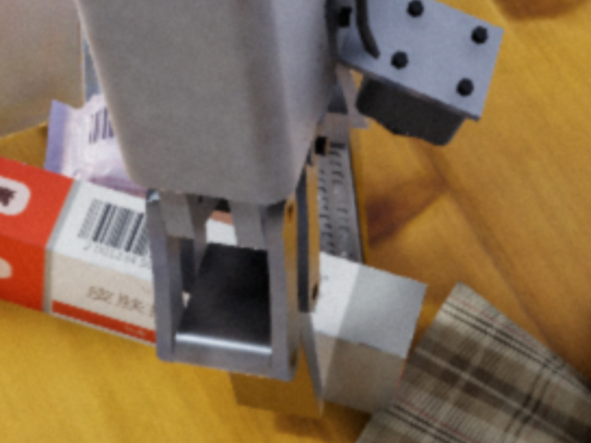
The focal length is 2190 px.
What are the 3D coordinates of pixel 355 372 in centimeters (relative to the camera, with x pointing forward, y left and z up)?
(59.5, -1.6, -4.1)

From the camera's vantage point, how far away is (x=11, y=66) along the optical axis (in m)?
0.712

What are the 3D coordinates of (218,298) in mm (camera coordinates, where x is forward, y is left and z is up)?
(530, 19, -19)

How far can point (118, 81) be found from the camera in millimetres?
459

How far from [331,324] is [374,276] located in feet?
0.066

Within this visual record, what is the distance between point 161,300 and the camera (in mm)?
519

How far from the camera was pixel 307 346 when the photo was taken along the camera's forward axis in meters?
0.558

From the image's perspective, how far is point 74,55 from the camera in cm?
72.8

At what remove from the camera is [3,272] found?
60.4cm

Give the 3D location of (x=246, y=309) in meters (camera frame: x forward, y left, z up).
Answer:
(0.528, 0.012, -0.021)

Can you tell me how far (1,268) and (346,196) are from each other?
0.098 metres

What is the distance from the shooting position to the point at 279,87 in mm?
455

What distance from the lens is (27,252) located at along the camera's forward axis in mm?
592

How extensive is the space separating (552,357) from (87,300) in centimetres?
13.2

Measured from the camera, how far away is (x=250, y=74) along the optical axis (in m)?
0.447
